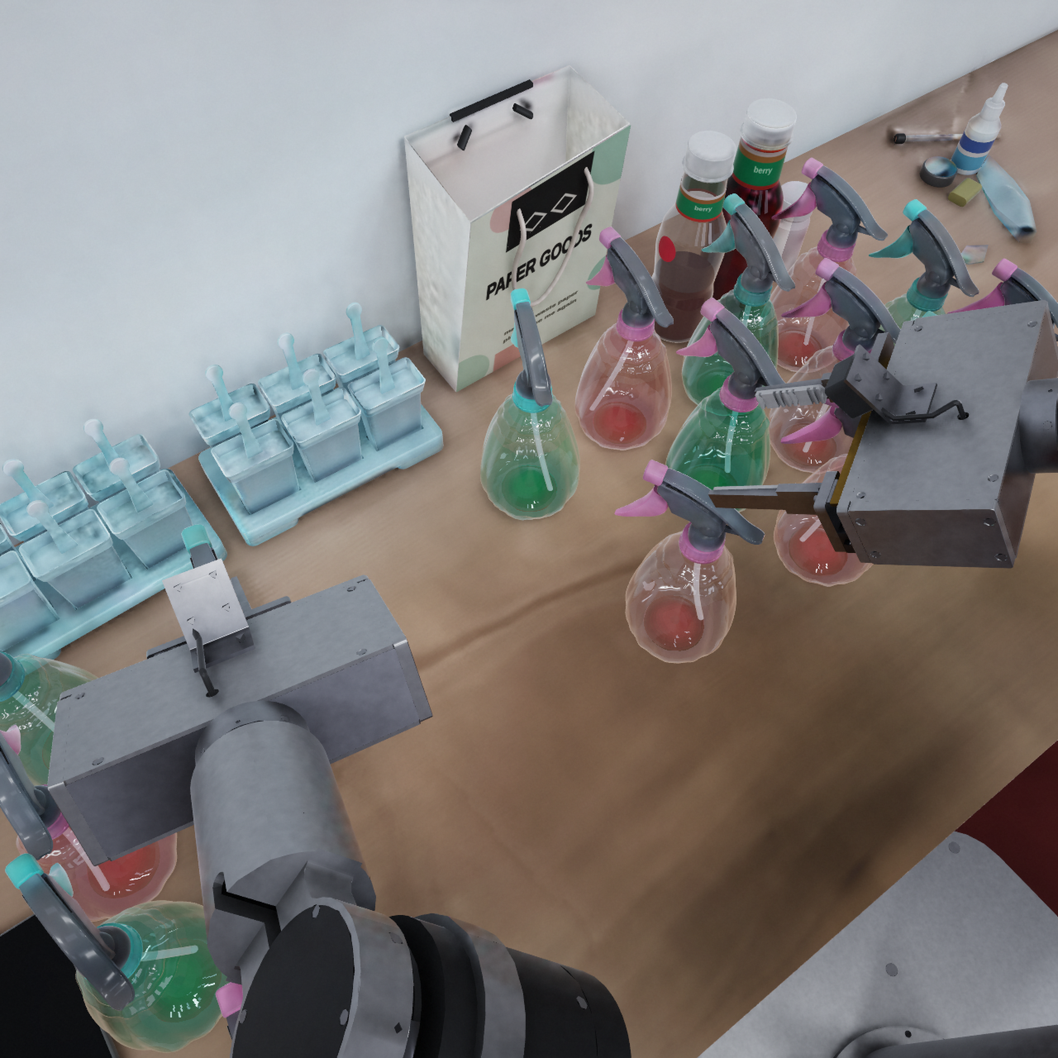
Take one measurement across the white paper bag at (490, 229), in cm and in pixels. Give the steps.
Actual size ≈ 18.2 cm
Edges: (413, 237), (612, 219)
Size in pixels = √((612 - 413)² + (237 - 219)²) = 200 px
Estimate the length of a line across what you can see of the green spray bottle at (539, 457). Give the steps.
Actual size ≈ 8.4 cm
Edges: (482, 456), (580, 458)
Size in pixels = √((580 - 482)² + (458 - 456)²) = 98 px
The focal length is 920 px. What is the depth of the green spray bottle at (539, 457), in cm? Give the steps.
Distance = focal length × actual size / size in pixels = 920 × 8.4 / 98 = 78.9 cm
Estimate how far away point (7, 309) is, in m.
0.644
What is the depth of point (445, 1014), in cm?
24.5
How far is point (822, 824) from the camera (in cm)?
68.4
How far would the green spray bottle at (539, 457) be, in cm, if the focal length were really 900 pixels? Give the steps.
Distance = focal length × actual size / size in pixels = 900 × 8.4 / 98 = 77.1 cm
